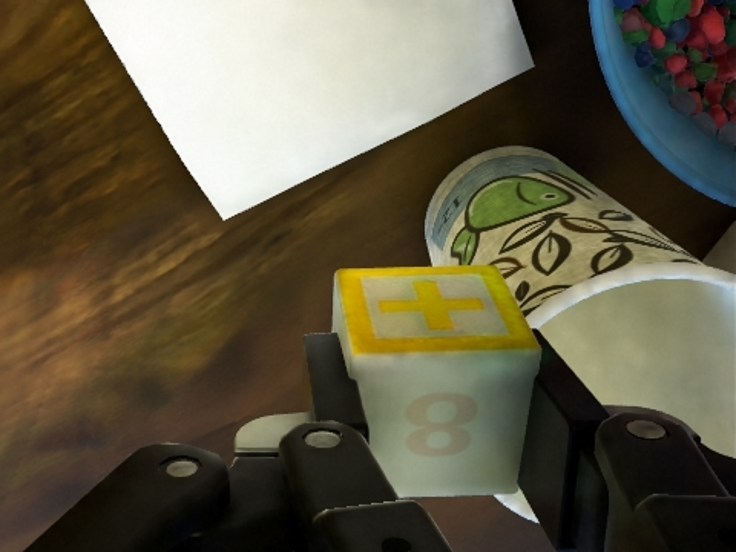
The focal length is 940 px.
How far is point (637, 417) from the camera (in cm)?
12.6
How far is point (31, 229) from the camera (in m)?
0.34
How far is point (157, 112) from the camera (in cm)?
31.7
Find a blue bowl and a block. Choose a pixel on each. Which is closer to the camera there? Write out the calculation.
Blue bowl: at (689, 154), depth ~ 27.4 cm
Block: at (446, 402), depth ~ 14.7 cm
Depths: 14.7 < 27.4
Closer: block
